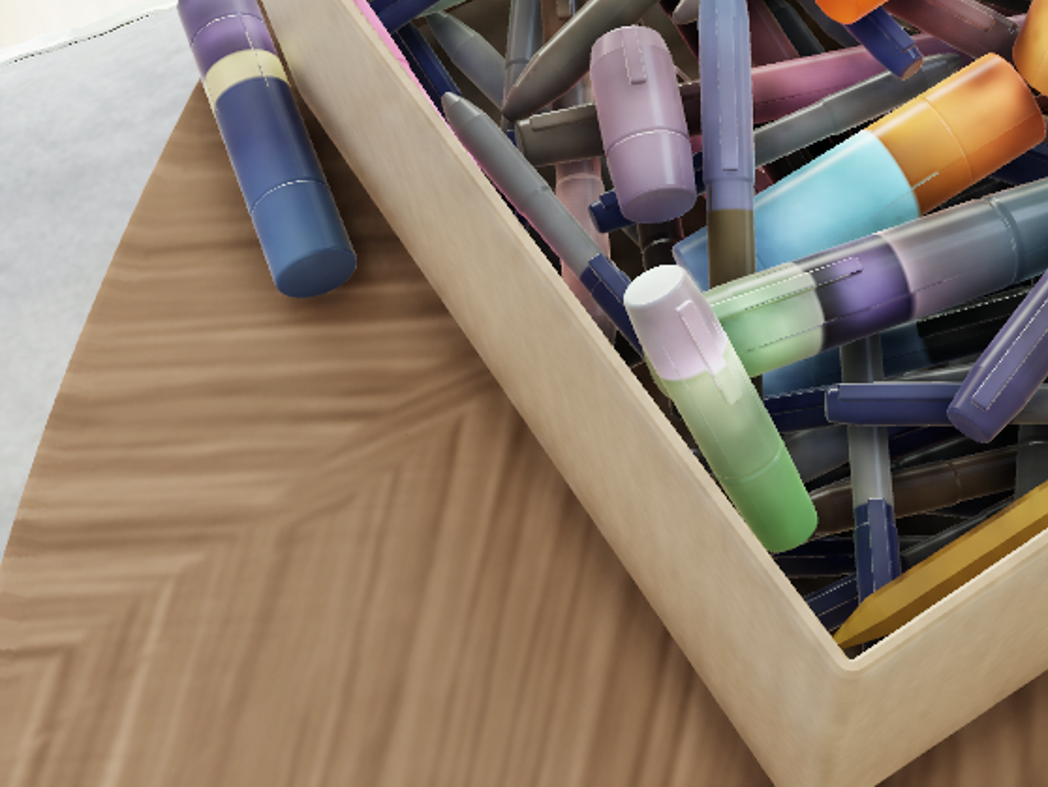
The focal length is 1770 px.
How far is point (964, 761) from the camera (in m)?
0.330
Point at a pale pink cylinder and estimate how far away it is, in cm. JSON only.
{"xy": [624, 57], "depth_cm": 32.8}
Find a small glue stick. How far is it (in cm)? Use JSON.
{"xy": [320, 258], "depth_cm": 37.0}
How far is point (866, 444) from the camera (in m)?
0.312
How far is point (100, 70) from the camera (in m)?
1.042
